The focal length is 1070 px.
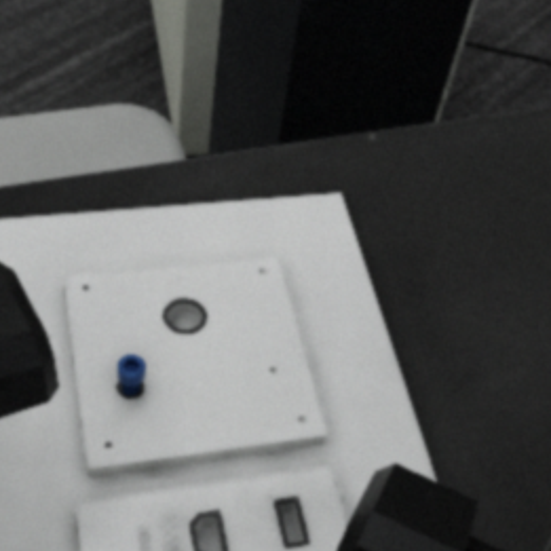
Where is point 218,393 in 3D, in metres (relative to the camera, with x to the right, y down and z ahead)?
(-0.027, 0.056, 0.506)

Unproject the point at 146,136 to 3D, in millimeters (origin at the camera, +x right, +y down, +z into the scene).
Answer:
(-161, -175, 1359)

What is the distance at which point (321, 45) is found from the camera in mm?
769

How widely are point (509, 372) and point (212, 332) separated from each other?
0.157 metres

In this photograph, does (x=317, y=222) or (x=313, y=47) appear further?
(x=313, y=47)

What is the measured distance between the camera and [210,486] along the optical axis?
1.558 feet

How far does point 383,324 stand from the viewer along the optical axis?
55.4 centimetres

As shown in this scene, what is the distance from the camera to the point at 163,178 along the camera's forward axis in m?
0.608

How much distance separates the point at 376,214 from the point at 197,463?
19.5 cm

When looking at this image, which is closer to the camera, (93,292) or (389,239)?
(93,292)

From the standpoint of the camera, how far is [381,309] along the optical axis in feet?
1.863

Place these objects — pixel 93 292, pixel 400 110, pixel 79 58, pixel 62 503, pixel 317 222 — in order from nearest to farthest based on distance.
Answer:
1. pixel 62 503
2. pixel 93 292
3. pixel 317 222
4. pixel 400 110
5. pixel 79 58

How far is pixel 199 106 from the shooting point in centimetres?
155.4

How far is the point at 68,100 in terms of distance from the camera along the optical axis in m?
1.704

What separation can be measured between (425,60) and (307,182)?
0.819ft

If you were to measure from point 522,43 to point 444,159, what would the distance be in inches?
54.44

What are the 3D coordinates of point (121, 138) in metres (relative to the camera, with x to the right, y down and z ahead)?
(-0.192, -0.171, 1.351)

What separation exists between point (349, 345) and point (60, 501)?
164 millimetres

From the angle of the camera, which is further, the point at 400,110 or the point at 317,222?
the point at 400,110

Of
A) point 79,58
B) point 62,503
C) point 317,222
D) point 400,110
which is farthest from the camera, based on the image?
point 79,58

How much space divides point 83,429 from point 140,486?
37 mm

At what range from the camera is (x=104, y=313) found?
527mm

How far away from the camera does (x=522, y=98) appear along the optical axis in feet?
6.041
